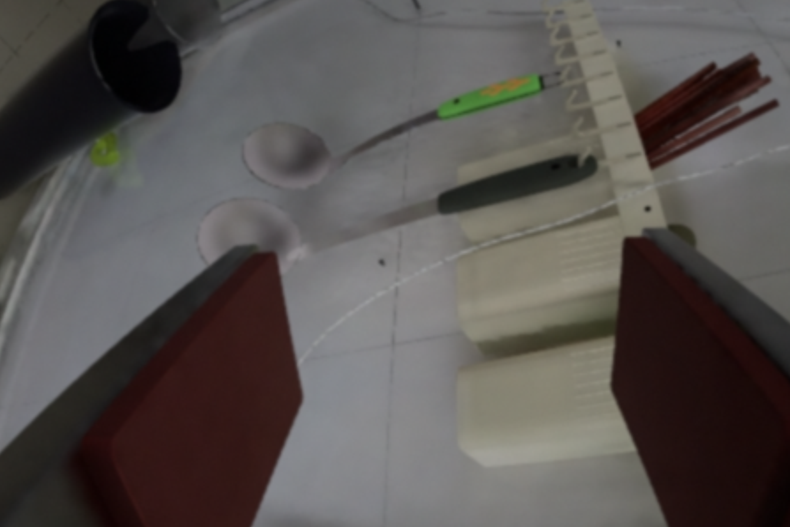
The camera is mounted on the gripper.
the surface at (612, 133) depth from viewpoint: 40 centimeters
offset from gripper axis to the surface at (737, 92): right by 21 centimeters; up by 3 centimeters
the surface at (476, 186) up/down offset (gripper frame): down by 5 centimeters
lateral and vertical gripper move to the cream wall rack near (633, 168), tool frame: right by 13 centimeters; down by 3 centimeters
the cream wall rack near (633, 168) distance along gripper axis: 32 centimeters
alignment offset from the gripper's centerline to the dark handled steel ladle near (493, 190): right by 3 centimeters; down by 5 centimeters
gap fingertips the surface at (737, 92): 39 centimeters
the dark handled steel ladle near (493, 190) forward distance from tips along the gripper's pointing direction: 34 centimeters
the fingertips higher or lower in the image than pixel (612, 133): lower
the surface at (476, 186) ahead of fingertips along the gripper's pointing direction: 35 centimeters
